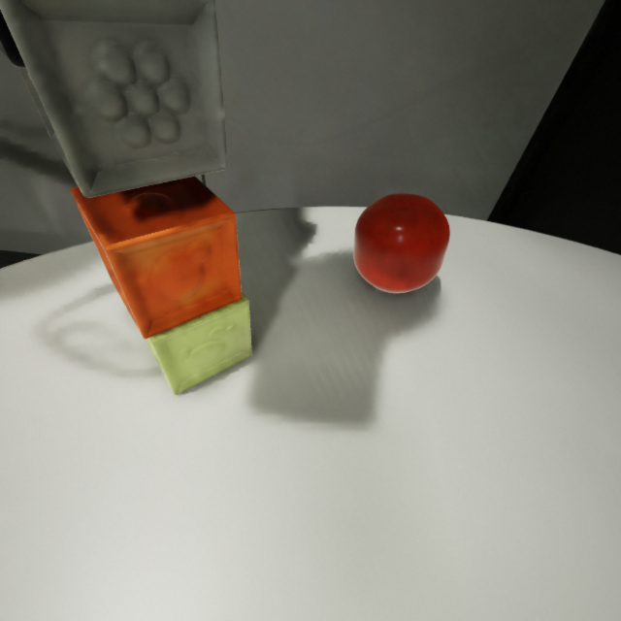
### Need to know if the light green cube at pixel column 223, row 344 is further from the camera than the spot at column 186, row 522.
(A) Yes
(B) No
A

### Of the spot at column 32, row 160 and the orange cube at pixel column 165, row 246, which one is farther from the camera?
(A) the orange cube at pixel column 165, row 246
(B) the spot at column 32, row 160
B

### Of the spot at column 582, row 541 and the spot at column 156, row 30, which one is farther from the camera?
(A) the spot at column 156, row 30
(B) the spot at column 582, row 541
B

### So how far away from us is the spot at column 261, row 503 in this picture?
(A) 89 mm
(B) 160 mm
B

